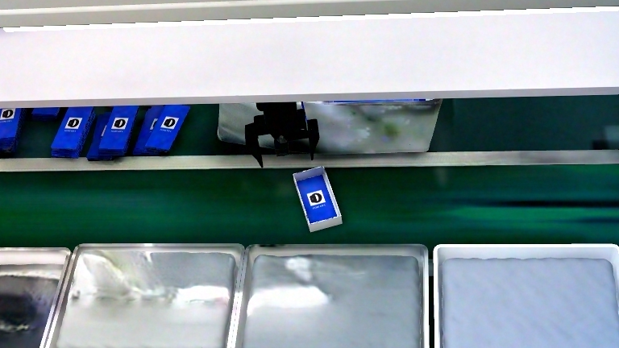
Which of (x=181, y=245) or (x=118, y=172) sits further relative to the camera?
(x=118, y=172)

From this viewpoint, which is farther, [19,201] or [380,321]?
[19,201]

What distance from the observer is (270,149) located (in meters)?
2.021

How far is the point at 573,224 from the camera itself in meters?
1.805

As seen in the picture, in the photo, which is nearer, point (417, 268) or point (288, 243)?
point (417, 268)

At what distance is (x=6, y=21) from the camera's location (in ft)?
3.640

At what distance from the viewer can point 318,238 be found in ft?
6.078

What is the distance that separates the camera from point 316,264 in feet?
5.696

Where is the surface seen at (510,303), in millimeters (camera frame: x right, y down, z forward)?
(370, 238, 1649)

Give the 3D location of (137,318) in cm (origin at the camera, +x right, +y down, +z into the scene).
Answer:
(-32.5, 27.3, 169.1)

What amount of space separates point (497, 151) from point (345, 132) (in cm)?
33.4

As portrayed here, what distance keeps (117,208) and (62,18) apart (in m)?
0.911

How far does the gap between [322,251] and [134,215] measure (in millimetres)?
447

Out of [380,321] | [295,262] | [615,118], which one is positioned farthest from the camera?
[615,118]

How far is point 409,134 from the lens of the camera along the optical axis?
75.82 inches

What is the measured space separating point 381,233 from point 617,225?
47.1 cm

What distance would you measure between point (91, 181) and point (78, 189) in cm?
3.4

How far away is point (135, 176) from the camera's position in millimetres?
2016

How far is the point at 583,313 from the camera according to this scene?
5.312 feet

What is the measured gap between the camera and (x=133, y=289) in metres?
1.731

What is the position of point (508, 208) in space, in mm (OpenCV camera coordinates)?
(410, 71, 1848)

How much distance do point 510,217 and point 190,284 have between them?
66.1cm

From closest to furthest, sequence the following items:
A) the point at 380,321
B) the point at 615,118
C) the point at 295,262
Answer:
the point at 380,321 → the point at 295,262 → the point at 615,118
